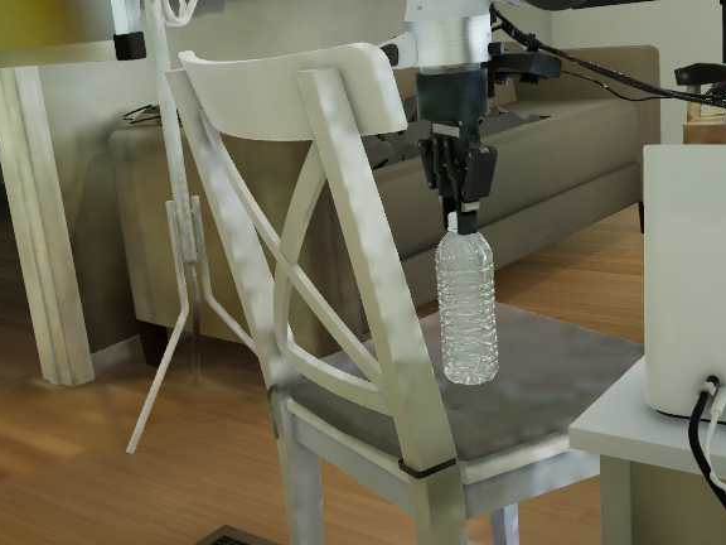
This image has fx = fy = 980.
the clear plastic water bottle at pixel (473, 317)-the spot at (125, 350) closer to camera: clear plastic water bottle at pixel (473, 317)
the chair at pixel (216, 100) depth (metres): 1.1
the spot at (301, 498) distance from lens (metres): 1.4
